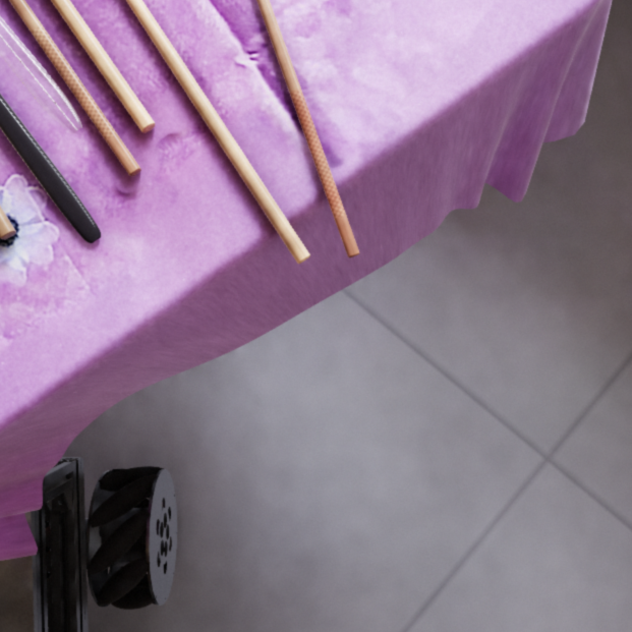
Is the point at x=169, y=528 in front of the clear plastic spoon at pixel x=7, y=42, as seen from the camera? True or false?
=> false
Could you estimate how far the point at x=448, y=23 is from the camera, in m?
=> about 0.389 m
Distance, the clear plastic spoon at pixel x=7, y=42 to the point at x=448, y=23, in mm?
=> about 219 mm
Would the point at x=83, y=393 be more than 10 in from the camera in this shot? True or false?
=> true
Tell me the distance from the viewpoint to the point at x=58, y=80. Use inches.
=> about 15.4 in
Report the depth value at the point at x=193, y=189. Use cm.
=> about 38.9 cm
